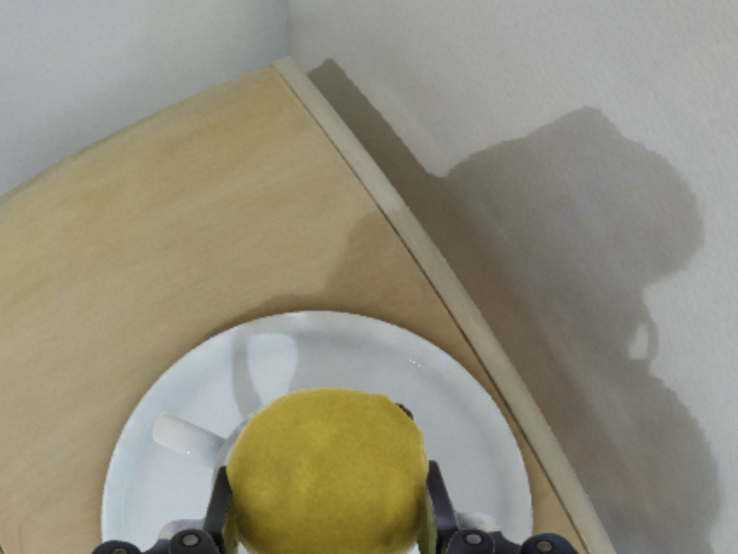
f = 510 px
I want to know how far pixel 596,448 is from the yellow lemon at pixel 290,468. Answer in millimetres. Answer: 407mm
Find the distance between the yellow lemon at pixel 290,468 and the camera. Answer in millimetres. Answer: 130mm
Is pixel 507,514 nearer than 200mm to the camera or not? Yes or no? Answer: No
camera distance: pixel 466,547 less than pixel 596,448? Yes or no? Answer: Yes
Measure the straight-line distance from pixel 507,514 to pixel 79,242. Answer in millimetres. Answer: 359mm
